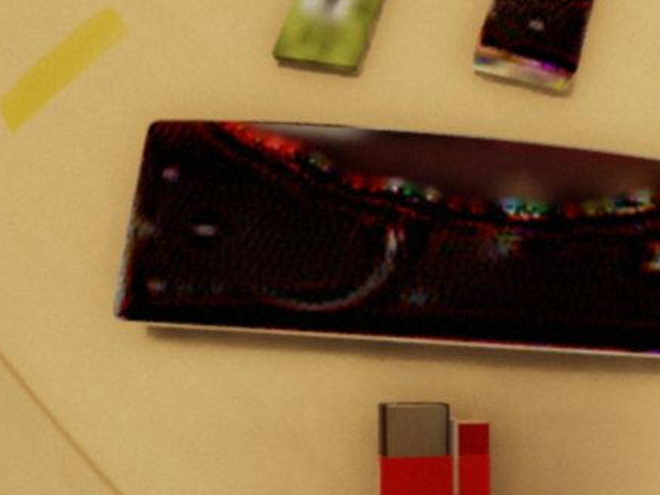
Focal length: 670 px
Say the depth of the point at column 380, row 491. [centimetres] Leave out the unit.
13.8
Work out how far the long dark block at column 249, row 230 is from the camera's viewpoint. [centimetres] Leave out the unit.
15.8
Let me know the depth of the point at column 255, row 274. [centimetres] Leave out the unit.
15.6
